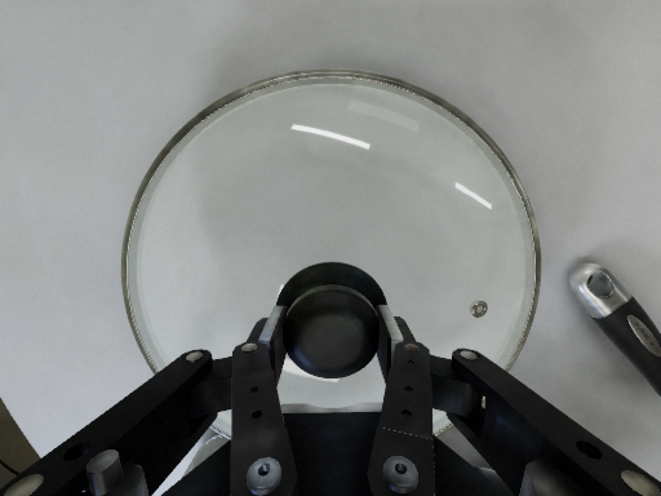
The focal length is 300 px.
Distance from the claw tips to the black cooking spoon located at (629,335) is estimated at 0.216 meters.
